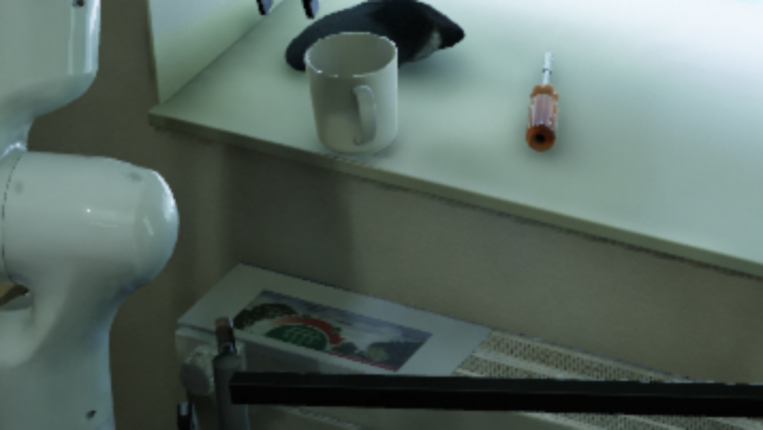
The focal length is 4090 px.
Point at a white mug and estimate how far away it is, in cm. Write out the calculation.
Position in the image: (351, 82)
Edge pixels: (351, 32), (351, 155)
Apparent size = 155 - 32 = 123 px
True size: about 12.8 cm
Depth = focal length * true size / apparent size = 4090 * 12.8 / 123 = 425.6 cm
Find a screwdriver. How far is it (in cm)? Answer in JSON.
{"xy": [548, 97], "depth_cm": 413.9}
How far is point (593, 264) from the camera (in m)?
4.034
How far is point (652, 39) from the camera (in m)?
4.292
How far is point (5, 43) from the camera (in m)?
3.298
